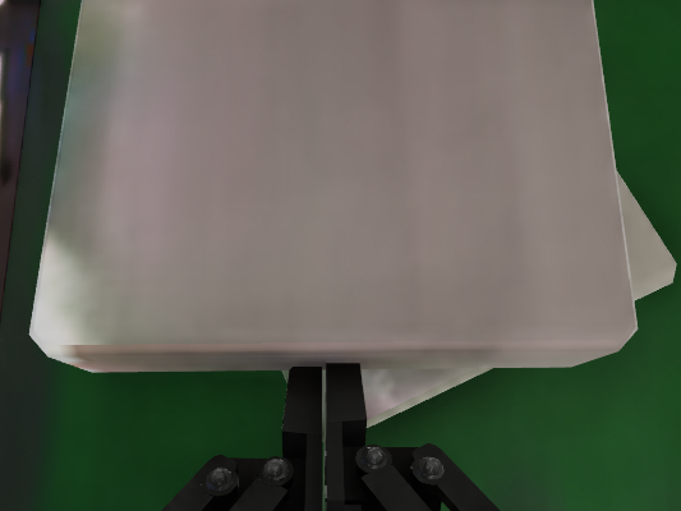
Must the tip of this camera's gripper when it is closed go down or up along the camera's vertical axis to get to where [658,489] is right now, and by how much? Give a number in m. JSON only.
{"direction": "down", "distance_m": 0.045}

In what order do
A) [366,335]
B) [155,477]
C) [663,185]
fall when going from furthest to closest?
[663,185] > [155,477] > [366,335]

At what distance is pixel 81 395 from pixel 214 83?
0.117 m

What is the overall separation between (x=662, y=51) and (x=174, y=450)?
229 millimetres

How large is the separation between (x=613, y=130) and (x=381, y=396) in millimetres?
136

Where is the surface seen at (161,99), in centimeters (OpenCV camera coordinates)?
(-4.0, -3.5, 13.8)

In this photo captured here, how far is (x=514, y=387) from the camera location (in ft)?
0.671

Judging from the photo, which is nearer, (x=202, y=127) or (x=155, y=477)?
(x=202, y=127)

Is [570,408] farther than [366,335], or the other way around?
[570,408]

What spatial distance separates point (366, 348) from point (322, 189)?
0.034 m

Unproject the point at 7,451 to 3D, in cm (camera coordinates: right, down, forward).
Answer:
(-10.5, 6.2, 19.4)

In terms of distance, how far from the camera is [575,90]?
0.462 feet

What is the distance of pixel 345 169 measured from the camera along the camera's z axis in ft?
0.439

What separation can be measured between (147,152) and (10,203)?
0.367ft

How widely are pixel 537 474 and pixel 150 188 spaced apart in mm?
146

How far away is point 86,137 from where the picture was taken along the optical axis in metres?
0.134

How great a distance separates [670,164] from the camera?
0.230m

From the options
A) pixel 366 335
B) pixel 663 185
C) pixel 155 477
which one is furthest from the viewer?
pixel 663 185

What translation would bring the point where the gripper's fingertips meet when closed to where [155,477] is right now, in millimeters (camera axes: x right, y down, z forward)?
(-54, 42, 46)

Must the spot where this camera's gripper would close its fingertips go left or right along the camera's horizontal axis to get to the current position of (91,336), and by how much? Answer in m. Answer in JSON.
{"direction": "left", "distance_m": 0.045}

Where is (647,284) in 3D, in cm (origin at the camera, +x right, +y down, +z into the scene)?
(8.9, 0.8, 18.5)

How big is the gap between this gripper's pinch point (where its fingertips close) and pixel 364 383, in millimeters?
31

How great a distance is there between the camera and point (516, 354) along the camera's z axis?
128mm

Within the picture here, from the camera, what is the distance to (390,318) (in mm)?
124

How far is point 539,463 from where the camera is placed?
7.80 inches

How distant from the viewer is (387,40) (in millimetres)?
143
